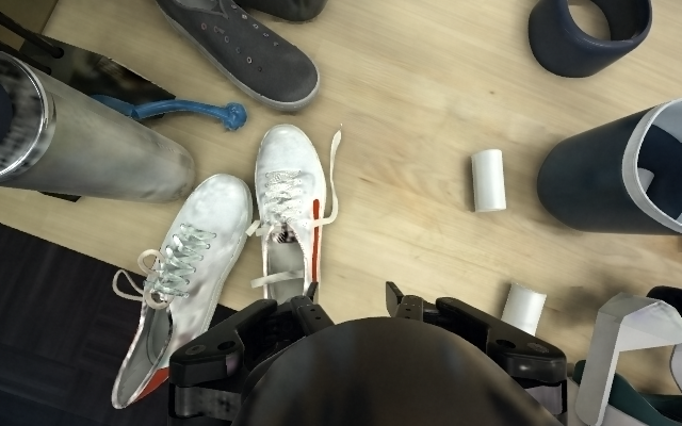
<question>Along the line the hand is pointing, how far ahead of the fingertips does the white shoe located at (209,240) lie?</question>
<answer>63 mm</answer>
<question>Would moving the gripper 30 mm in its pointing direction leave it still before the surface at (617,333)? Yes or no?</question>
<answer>yes</answer>
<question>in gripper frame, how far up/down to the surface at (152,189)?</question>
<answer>up by 95 mm</answer>
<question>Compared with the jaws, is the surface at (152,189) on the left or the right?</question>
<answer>left</answer>
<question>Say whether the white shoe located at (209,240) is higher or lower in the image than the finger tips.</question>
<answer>higher</answer>
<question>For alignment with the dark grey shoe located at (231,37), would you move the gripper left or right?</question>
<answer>left</answer>
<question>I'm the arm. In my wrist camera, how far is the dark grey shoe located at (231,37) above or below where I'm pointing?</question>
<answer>up by 272 mm</answer>
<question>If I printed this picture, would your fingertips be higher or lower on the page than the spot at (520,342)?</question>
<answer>higher</answer>
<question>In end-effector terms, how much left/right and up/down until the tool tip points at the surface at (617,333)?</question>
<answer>right by 307 mm, then down by 70 mm</answer>
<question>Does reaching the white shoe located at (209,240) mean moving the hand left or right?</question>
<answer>left</answer>
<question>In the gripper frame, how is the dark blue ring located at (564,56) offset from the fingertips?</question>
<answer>right by 303 mm, then up by 289 mm, then forward by 115 mm</answer>
